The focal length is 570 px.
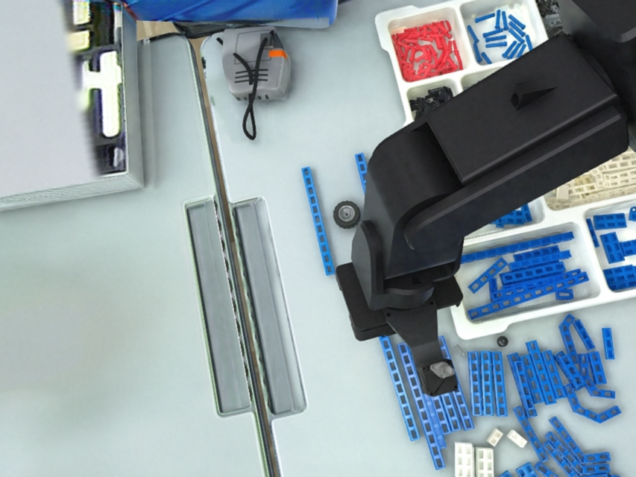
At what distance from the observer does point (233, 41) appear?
2.258 ft

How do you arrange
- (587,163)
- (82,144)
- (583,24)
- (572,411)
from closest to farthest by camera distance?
(583,24), (587,163), (572,411), (82,144)

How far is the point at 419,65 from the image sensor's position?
0.671 metres

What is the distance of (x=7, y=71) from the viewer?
0.687 meters

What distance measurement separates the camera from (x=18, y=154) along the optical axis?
65.9 centimetres

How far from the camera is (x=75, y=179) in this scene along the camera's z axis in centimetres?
64.2

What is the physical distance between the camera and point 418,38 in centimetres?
68.4

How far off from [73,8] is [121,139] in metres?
0.191

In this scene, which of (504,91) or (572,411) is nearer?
(504,91)

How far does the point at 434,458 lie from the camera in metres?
0.566

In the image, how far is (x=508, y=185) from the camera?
35.2cm

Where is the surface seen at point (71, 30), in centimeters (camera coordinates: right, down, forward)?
(-29.8, -25.2, 69.0)

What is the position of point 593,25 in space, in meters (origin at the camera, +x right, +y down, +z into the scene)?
(0.153, -0.119, 0.317)

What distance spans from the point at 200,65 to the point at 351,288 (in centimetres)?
108.4

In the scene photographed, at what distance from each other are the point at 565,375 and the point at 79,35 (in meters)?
0.670

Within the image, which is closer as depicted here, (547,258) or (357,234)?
(357,234)

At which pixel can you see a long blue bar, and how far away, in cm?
(414, 423), 57.6 cm

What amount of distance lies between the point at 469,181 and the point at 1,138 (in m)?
0.564
